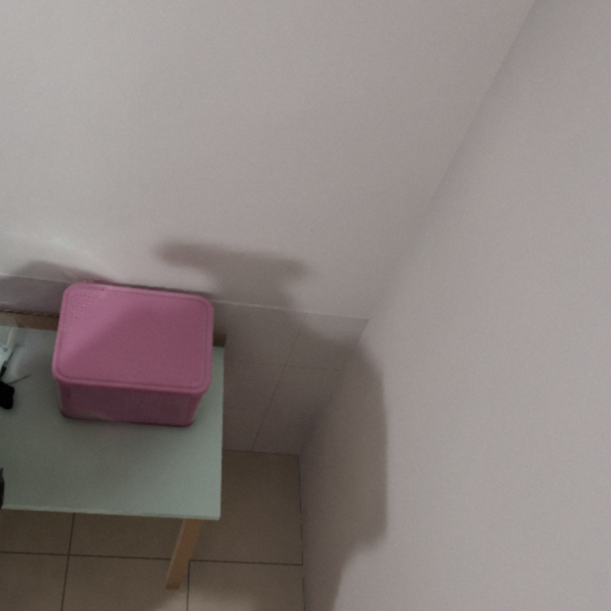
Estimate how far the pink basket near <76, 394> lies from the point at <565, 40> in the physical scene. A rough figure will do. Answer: 136cm.
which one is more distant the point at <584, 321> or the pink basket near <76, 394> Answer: The pink basket near <76, 394>.
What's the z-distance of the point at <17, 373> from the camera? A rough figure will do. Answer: 213cm.
